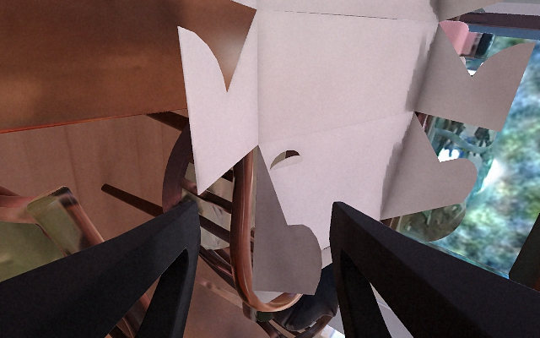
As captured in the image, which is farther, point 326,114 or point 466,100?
point 466,100

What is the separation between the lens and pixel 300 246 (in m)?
0.157

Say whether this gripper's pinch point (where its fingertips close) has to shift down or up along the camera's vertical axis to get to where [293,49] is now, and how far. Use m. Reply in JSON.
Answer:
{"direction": "up", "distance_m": 0.080}

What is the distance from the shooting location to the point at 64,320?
0.036 m

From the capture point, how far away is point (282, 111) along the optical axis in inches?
6.96

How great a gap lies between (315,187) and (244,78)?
0.106 metres

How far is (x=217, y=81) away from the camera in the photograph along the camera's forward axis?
122 millimetres

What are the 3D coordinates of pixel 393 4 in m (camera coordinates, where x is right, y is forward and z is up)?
(0.080, 0.200, 0.106)

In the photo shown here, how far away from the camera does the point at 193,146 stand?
0.112 metres

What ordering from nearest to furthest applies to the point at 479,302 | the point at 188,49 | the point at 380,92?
the point at 479,302, the point at 188,49, the point at 380,92

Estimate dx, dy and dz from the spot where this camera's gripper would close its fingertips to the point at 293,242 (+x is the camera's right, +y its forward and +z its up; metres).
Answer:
(0.014, 0.067, -0.023)

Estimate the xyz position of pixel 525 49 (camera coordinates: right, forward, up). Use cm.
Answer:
(16.3, 19.7, 7.6)

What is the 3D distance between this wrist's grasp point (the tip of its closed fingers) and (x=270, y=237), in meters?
0.093

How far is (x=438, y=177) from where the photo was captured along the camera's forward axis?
25.8 centimetres

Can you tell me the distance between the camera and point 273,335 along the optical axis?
1.595 metres

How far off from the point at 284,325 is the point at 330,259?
1.331m

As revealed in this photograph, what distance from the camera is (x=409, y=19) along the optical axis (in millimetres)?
211

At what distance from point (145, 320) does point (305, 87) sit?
144 millimetres

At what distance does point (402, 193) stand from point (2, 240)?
60.2 cm

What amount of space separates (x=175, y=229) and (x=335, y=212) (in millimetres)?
44

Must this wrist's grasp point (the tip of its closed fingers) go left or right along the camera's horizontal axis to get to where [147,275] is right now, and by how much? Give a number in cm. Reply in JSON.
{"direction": "left", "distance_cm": 2.1}

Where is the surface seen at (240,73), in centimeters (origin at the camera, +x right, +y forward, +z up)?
(-1.4, 14.0, 4.3)

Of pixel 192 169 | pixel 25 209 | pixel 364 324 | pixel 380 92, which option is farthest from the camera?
pixel 192 169

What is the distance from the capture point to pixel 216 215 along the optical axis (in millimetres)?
968

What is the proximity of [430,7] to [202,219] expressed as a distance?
69.8 centimetres

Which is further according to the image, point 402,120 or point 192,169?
point 192,169
